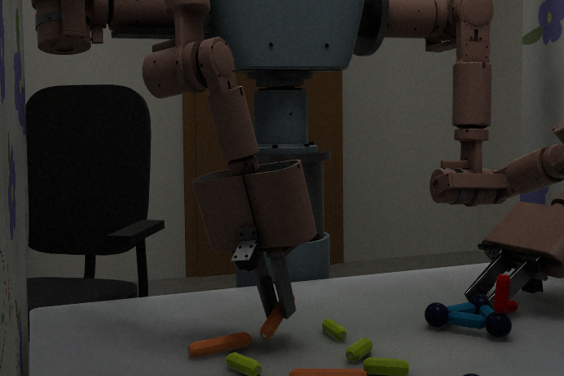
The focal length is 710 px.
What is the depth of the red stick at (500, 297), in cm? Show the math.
Real size ≈ 5.2 cm
Edges: (499, 313), (504, 273)
Apparent size = √((504 − 499)² + (313 − 273)²) = 40 px
Depth = focal length × real size ÷ apparent size = 710 × 5.2 ÷ 40 = 92.3 cm
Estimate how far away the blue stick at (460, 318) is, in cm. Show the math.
Real size ≈ 4.8 cm
Edges: (447, 317), (484, 322)
Apparent size = √((484 − 447)² + (322 − 317)²) = 37 px
Depth = focal length × real size ÷ apparent size = 710 × 4.8 ÷ 37 = 92.1 cm
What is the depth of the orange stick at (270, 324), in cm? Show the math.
Real size ≈ 4.6 cm
Edges: (262, 338), (281, 309)
Apparent size = √((281 − 262)² + (338 − 309)²) = 35 px
Depth = focal length × real size ÷ apparent size = 710 × 4.6 ÷ 35 = 93.3 cm
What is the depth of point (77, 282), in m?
2.27
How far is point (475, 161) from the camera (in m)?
1.35
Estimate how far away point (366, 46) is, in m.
1.35
